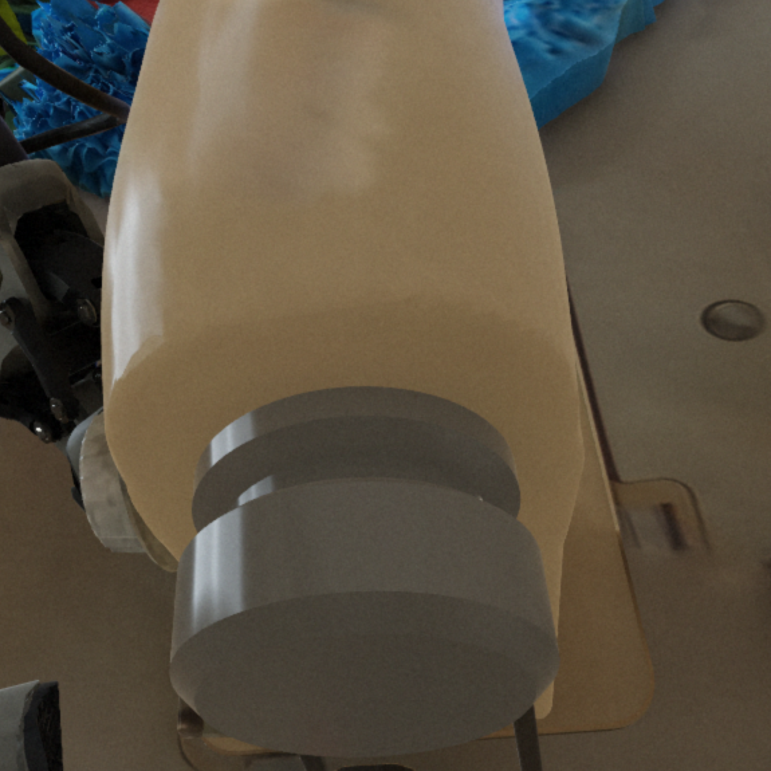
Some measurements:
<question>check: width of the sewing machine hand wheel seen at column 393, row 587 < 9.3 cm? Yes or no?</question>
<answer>yes</answer>
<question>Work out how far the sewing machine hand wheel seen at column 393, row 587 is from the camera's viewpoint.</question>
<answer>The depth is 14.1 cm.</answer>
